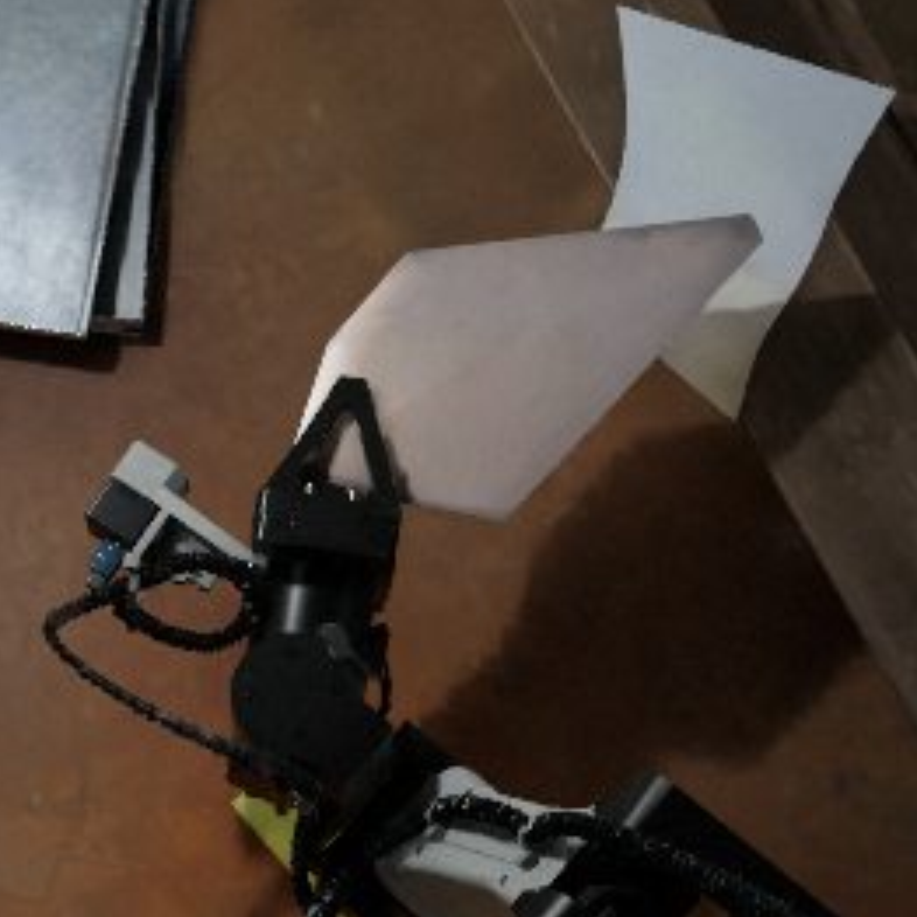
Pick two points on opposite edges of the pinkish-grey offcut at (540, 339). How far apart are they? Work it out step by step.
Physical size ≈ 11.3 cm
Opposite edges: (441, 248), (611, 405)
Size in pixels = sqrt((611 - 441)^2 + (405 - 248)^2) = 231 px
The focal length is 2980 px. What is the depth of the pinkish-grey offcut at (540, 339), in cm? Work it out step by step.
Distance = focal length * physical size / size in pixels = 2980 * 11.3 / 231 = 145.8 cm
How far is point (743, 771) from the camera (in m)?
1.555
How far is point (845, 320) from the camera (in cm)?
150.4
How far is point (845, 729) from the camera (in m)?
1.555
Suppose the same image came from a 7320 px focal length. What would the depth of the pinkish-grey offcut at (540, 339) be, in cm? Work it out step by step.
Distance = focal length * physical size / size in pixels = 7320 * 11.3 / 231 = 358.1 cm
